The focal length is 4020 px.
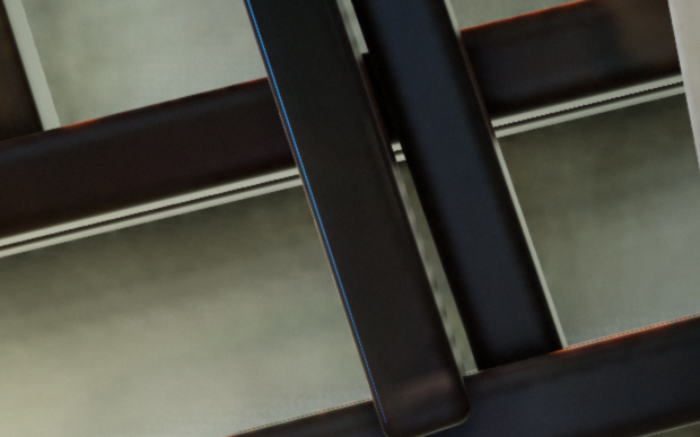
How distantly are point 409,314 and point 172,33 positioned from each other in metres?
0.19

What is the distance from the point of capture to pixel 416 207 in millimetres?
1040

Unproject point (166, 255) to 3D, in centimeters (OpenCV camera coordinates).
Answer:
(-4.8, 1.0, 104.8)

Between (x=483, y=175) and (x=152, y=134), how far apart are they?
0.304 feet

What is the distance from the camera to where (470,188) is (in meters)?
0.95

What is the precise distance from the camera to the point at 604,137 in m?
1.04

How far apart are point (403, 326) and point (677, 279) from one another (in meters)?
0.11

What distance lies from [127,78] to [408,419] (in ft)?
0.66

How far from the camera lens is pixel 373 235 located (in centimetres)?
92.8

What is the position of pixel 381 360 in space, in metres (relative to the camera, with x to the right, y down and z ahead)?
(0.007, 0.033, 0.924)

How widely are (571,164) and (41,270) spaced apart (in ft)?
0.47

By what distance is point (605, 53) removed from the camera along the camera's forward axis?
38.79 inches

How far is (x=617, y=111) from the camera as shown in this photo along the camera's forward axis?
3.428ft

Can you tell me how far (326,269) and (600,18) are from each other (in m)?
0.10

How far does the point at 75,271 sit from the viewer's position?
3.451 feet

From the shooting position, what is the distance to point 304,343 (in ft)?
3.35

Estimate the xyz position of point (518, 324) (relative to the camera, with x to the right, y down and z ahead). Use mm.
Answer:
(40, 25, 952)

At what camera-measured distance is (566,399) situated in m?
0.93
